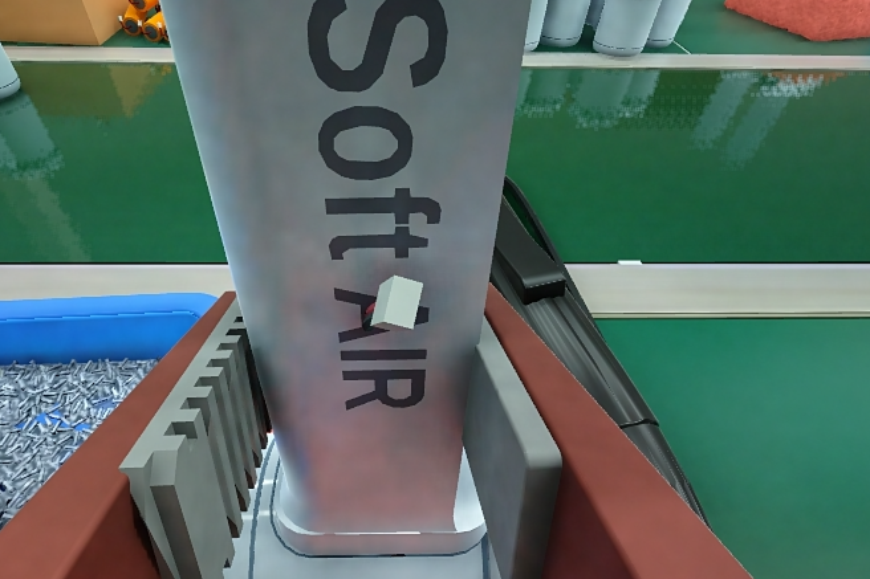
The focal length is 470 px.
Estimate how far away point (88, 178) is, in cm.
31.6
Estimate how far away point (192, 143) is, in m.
0.350
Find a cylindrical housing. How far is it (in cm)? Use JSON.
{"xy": [612, 17], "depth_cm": 46.4}
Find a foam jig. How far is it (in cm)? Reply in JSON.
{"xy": [828, 19], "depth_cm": 51.6}
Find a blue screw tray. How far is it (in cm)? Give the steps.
Position in the image: (121, 317)
Opposite edges: (44, 298), (47, 364)
Size in the image = sqrt((47 - 44)**2 + (364 - 298)**2) = 66 px
Real size ~ 2.9 cm
Depth = focal length * real size / size in the image = 470 * 2.9 / 66 = 20.7 cm
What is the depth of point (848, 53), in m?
0.507
